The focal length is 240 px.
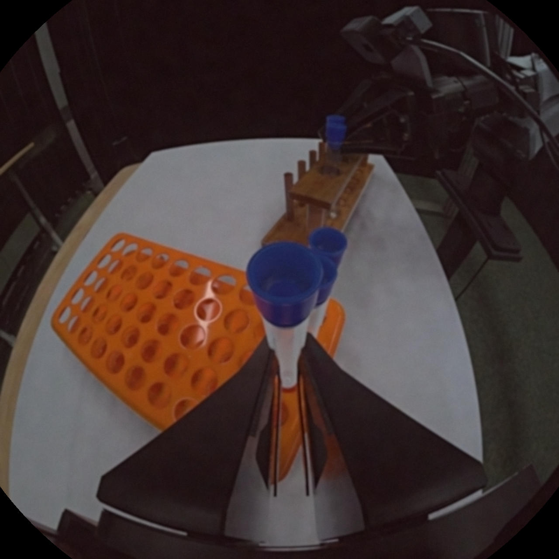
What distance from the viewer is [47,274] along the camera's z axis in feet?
0.892

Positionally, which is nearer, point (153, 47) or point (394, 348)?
point (394, 348)

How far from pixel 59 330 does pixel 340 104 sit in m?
1.474

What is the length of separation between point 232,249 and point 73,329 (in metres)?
0.194

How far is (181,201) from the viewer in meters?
0.313

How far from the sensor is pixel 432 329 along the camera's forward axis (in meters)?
0.186

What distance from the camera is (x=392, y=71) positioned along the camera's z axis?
86.0cm

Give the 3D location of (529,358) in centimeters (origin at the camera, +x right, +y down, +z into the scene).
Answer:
(112.0, 35.4, 61.1)

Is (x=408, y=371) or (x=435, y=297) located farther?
(x=435, y=297)

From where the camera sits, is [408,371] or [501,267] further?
[501,267]

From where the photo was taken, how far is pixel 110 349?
0.138 meters

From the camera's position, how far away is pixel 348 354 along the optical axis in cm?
18.0

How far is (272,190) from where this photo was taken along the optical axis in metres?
0.315

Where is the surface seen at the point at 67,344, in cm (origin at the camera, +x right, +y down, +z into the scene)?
(-17.4, 5.3, 13.8)

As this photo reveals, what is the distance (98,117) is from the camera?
2.635 ft

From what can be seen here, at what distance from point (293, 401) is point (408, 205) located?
0.980 feet

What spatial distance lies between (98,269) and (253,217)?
0.184 meters
